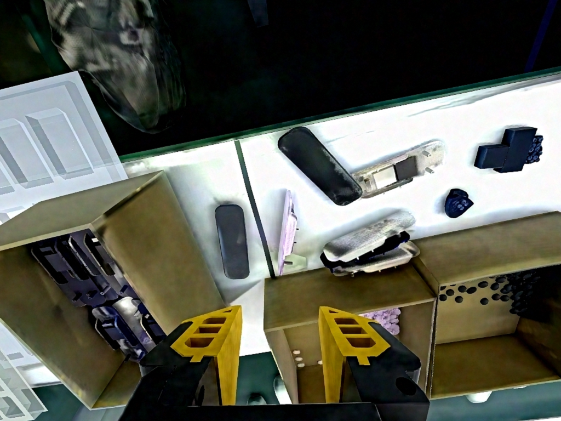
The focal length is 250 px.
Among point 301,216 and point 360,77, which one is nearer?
point 301,216

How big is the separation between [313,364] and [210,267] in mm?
252

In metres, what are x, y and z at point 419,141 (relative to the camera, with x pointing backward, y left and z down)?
(-0.244, -0.138, -0.068)

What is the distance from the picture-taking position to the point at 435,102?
0.747 feet

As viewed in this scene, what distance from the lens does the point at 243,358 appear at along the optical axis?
0.409 metres

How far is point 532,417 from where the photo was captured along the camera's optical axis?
1.715 ft

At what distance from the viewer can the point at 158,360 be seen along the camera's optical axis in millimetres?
86

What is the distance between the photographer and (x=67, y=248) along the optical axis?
8.94 inches

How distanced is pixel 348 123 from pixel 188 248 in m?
0.208

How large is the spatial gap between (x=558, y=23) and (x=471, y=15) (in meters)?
0.206

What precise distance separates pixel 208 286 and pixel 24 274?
0.165 m

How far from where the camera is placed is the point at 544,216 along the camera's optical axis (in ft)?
0.916

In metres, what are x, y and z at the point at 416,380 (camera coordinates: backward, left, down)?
(-0.084, -0.046, 0.058)

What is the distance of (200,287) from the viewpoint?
281 mm

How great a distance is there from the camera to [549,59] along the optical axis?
23.84 inches

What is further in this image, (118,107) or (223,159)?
(118,107)

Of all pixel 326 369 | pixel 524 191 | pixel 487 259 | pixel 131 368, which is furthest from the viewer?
pixel 131 368
